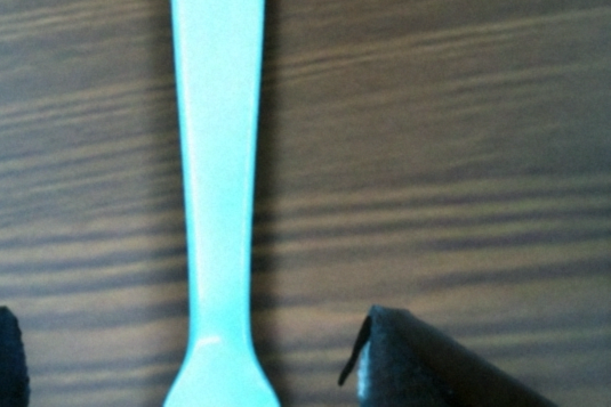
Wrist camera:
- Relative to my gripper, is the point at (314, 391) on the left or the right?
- Right, that's it.
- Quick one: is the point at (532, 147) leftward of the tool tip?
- No
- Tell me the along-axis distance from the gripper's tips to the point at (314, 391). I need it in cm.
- 3.8 cm forward.
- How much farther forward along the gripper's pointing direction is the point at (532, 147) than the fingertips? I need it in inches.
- Approx. 2.5 in.
